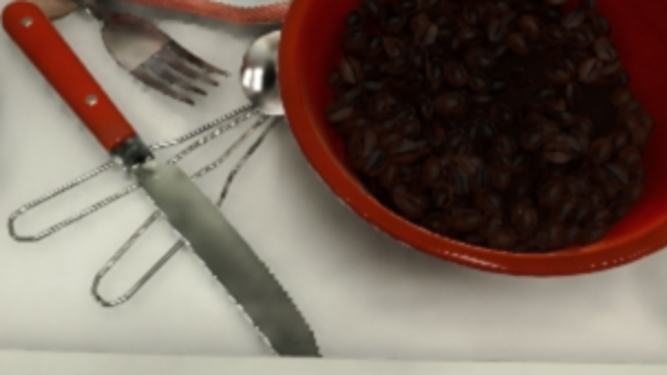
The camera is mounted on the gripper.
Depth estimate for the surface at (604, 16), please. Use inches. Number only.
13.5
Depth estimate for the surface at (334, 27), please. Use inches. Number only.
12.8
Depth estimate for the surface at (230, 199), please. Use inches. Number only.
13.0
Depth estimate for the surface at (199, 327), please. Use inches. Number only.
12.0
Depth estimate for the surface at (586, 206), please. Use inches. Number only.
11.8
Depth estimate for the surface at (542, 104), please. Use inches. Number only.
12.8
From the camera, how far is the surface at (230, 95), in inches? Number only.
13.9
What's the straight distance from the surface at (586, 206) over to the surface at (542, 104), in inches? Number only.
1.8
